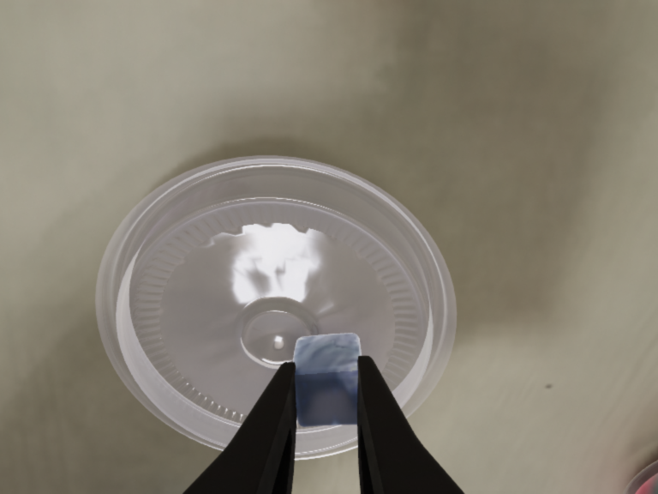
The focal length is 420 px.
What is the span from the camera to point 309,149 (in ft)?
0.364

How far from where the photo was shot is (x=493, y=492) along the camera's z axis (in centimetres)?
16.3

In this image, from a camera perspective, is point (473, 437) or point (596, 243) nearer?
point (596, 243)

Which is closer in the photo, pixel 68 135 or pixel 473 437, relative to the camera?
pixel 68 135

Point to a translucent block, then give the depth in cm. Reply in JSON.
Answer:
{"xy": [337, 356], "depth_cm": 10.9}

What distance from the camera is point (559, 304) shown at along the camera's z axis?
0.129m

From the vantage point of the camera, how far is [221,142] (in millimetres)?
111

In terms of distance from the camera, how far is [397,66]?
103mm

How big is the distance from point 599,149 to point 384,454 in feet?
0.314

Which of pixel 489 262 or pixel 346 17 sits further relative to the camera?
pixel 489 262

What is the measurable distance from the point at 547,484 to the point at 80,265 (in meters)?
0.182

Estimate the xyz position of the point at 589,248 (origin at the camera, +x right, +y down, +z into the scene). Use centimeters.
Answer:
(7.6, 0.0, 12.1)

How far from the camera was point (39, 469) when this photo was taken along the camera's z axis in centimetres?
16.0

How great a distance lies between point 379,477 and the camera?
0.062 meters

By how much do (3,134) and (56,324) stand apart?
0.058m

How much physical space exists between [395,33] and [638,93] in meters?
0.063

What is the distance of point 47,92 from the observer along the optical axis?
0.106 metres

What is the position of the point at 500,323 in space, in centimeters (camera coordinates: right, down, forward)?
(5.4, 2.4, 13.2)
